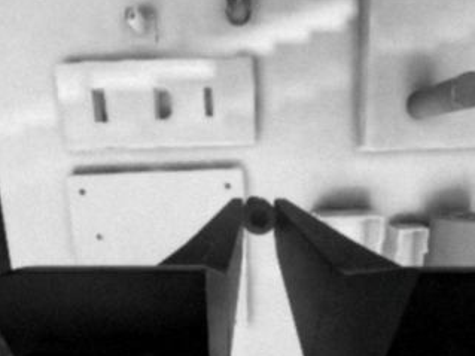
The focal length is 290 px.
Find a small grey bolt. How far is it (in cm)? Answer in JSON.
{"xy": [262, 213], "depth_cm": 10.9}
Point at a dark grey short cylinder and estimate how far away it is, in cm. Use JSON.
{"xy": [442, 96], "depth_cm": 13.9}
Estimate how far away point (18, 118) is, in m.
0.18
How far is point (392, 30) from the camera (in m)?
0.16
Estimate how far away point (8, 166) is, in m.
0.19
